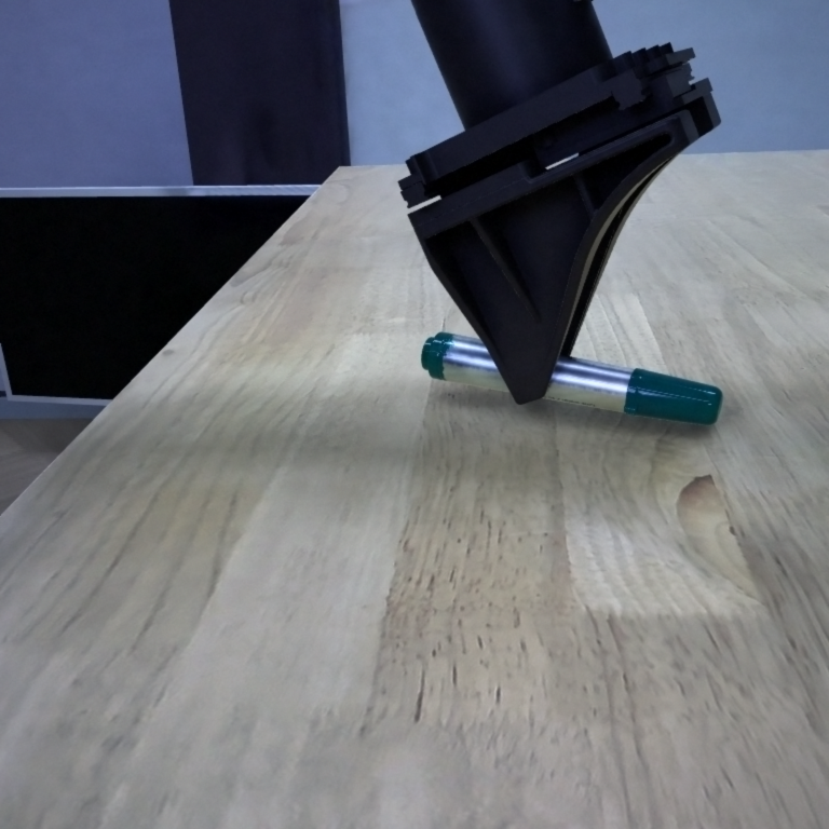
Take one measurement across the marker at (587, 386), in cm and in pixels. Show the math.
True span ~ 1.8 cm
Opposite edges: (584, 405), (592, 360)
Apparent span = sqrt((592 - 584)**2 + (405 - 360)**2) = 46 px
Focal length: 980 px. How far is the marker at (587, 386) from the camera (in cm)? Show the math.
Depth = focal length * true span / apparent span = 980 * 1.8 / 46 = 38.3 cm
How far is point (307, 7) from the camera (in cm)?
183.7
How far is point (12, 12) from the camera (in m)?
1.898
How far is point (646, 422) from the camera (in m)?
0.375
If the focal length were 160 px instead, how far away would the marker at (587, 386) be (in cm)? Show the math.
Depth = focal length * true span / apparent span = 160 * 1.8 / 46 = 6.3 cm
